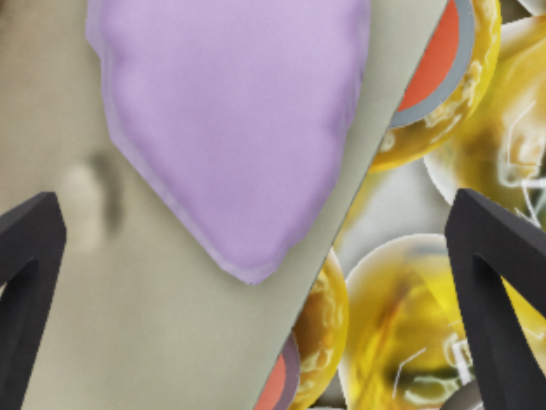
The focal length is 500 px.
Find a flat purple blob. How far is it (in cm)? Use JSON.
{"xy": [182, 28], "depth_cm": 14.7}
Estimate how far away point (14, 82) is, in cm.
16.5
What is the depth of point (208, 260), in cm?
17.8
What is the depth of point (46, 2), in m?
0.160
